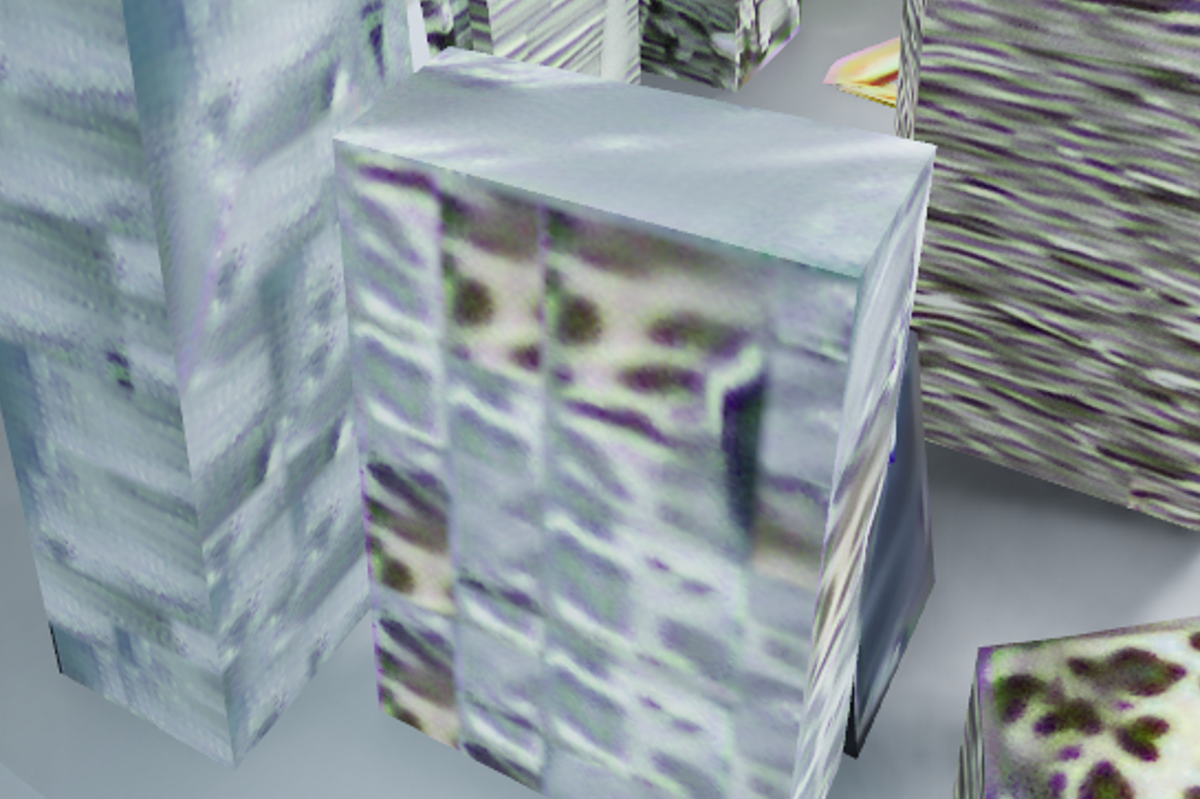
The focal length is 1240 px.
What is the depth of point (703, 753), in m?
0.314
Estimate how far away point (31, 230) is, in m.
0.315
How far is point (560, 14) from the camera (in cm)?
61.9
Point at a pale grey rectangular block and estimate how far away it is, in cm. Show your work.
Location: (558, 573)
Endpoints: (354, 420), (882, 503)
Apparent size = √((882 − 354)² + (503 − 420)²) = 534 px
Physical size ≈ 13.7 cm
Distance = focal length × physical size ÷ apparent size = 1240 × 13.7 ÷ 534 = 31.8 cm
